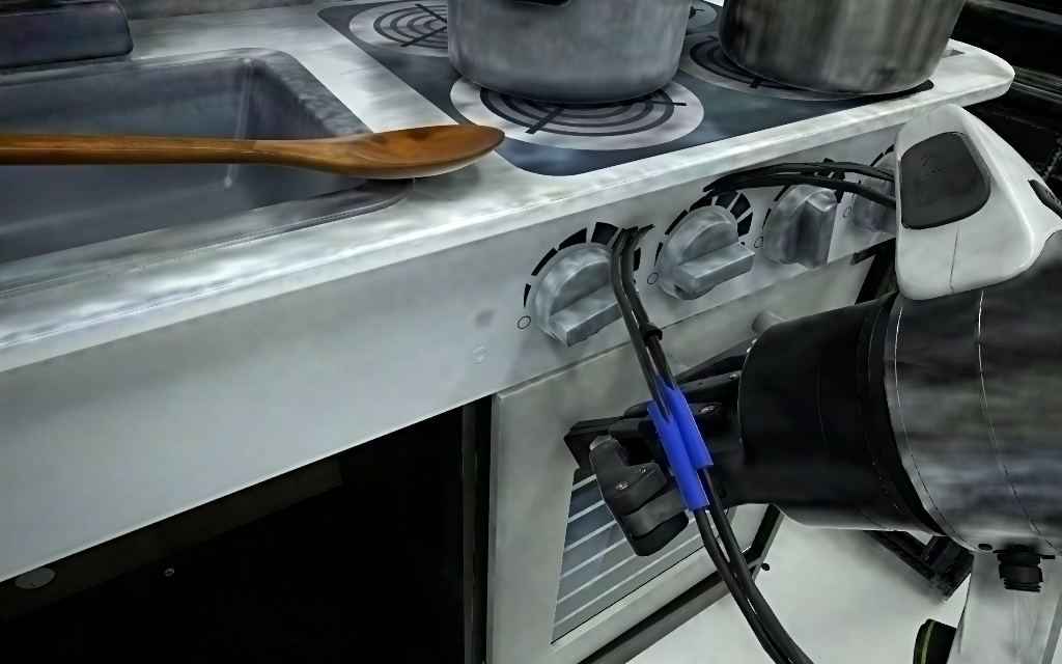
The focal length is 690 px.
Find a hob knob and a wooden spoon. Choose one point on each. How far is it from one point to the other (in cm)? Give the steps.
Hob knob: at (705, 243), depth ≈ 31.5 cm
Wooden spoon: at (35, 150), depth ≈ 22.6 cm
Gap in the image plane ≈ 24.3 cm
Depth gap = 31.5 − 22.6 = 8.9 cm
Straight-line distance = √(gap in the image plane² + depth gap²) = √(24.3² + 8.9²) = 25.9 cm
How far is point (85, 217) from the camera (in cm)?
31.4
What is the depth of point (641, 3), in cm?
28.9
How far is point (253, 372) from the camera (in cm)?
23.3
